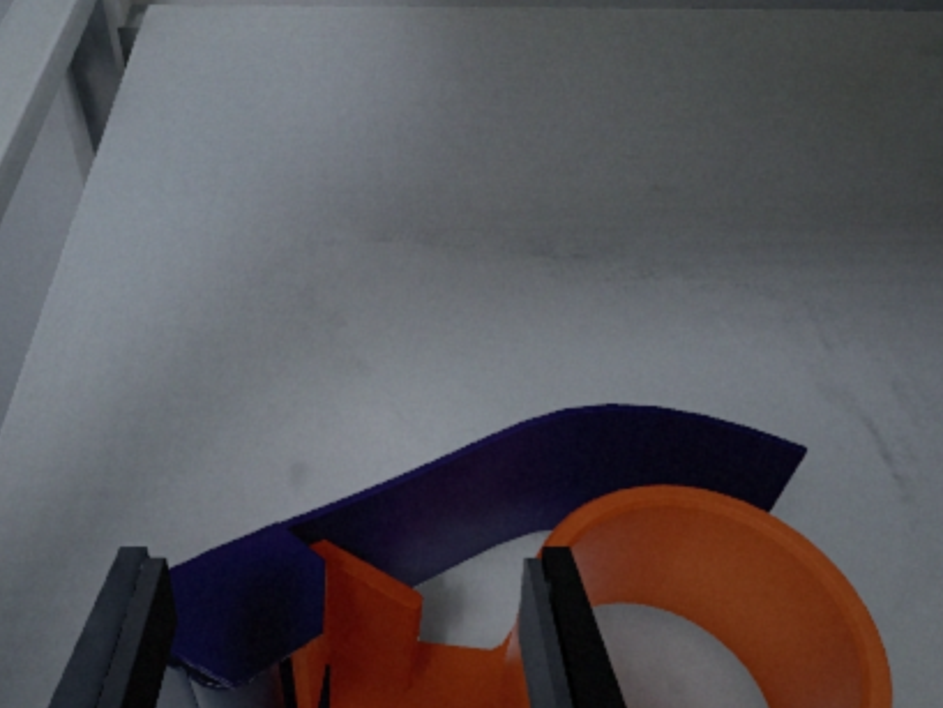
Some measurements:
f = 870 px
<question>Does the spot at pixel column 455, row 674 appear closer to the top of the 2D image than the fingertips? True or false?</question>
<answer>False.</answer>
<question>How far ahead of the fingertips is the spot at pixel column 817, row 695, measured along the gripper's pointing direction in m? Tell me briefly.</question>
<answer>About 0.032 metres along the axis.</answer>
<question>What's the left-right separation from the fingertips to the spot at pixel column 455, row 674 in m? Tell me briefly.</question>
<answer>Maybe 0.024 metres right.</answer>
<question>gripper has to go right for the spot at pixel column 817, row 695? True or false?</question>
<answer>true</answer>
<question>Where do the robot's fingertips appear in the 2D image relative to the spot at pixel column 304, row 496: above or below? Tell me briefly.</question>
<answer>In the 2D image, the robot's fingertips are below the spot at pixel column 304, row 496.</answer>
